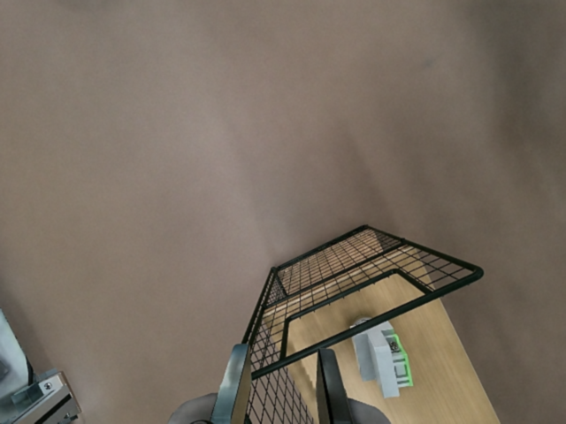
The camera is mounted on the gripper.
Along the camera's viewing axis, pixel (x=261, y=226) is 39.7 centimeters out.
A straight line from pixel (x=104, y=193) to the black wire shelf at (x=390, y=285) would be 43.1 centimeters long.
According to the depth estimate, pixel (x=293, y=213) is 39.3 centimeters from the camera.
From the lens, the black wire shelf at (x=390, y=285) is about 22.9 centimeters away.
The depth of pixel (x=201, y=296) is 40.8 centimeters.
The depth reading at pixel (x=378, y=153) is 38.2 centimeters.
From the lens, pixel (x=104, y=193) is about 40.8 centimeters away.
